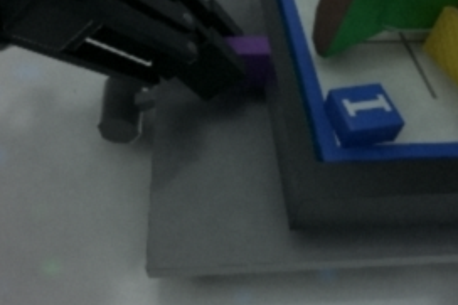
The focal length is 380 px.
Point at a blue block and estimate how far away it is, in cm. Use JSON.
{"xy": [361, 128], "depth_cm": 9.7}
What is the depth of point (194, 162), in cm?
12.3
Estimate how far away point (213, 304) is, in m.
0.122
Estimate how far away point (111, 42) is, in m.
0.099
